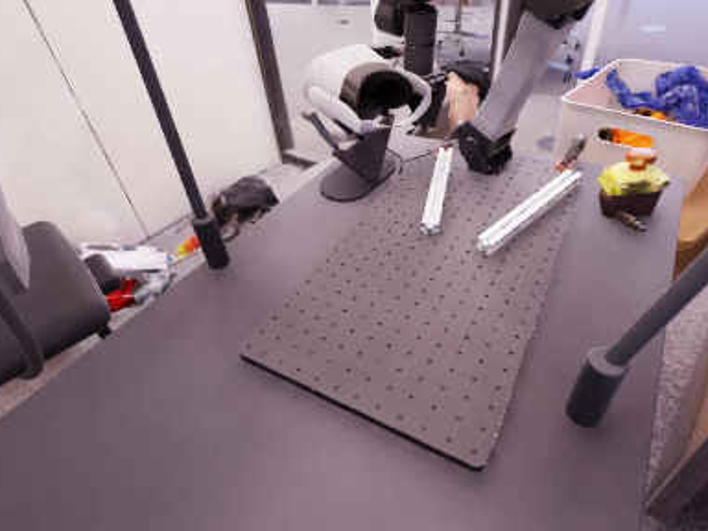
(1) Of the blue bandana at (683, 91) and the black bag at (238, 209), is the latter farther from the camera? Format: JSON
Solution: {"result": true}
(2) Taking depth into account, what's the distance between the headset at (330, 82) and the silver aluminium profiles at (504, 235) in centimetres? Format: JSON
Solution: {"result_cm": 34.9}
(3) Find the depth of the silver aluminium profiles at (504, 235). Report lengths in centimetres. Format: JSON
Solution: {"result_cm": 59.7}
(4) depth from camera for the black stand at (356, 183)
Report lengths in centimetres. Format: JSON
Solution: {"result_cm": 80.3}
